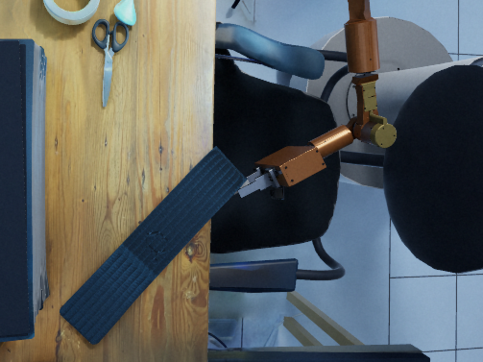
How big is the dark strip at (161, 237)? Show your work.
Actual span ≈ 42.8 cm
Endpoints: (75, 329), (232, 163)
Span in the image = sqrt((232 - 75)^2 + (329 - 163)^2) = 228 px
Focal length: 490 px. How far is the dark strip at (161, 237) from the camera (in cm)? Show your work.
Distance from the camera = focal length * actual span / span in the image = 490 * 42.8 / 228 = 92.0 cm
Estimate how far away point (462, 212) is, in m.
0.923
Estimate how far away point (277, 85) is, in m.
1.273
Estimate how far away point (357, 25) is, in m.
0.910
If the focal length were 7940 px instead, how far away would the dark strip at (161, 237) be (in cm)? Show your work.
Distance from the camera = focal length * actual span / span in the image = 7940 * 42.8 / 228 = 1490.5 cm
